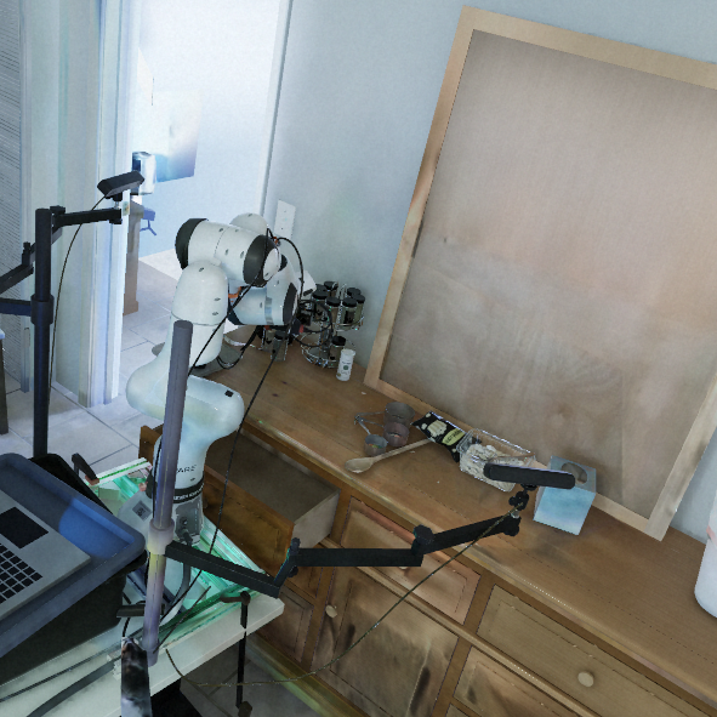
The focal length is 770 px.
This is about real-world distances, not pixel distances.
Q: dist pixel (430, 716) to pixel (33, 533)? A rough figure will do.
A: approx. 1.2 m
Q: Compare the depth of the laptop near (1, 575) and pixel (562, 589); which is closer to the camera?
A: the laptop near (1, 575)
Q: Depth comparison between pixel (430, 716) and pixel (643, 172): which is farther?
A: pixel (430, 716)
Q: Is pixel (33, 533) more than 3 m from where the picture was taken?
A: no
Q: Find out if pixel (474, 27) is farther than 4 m from the camera
A: no
